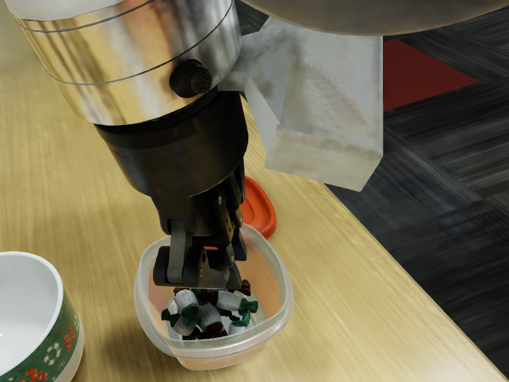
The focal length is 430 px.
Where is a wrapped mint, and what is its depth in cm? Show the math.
Position in the image: (229, 302)
Edges: (198, 292), (257, 309)
Size in pixels = sqrt((257 - 198)^2 + (309 - 292)^2) = 61 px
Physical size: about 5.3 cm
Depth = focal length * physical size / size in pixels = 430 * 5.3 / 61 = 37.4 cm
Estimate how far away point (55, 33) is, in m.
0.150
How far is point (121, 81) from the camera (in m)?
0.161
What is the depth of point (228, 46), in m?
0.174
